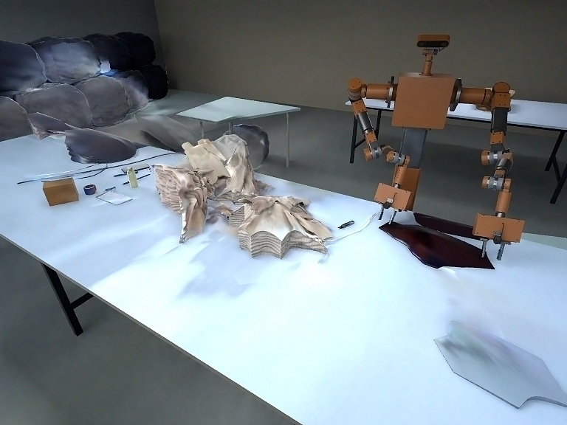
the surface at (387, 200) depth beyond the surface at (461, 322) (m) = 0.5
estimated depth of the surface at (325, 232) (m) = 1.5
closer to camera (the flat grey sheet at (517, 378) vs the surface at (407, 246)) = flat grey sheet at (517, 378)
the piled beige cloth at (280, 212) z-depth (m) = 1.5
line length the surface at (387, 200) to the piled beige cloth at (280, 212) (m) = 0.5
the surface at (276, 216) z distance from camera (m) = 1.4
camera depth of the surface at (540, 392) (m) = 0.9
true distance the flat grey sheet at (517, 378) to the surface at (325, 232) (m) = 0.8
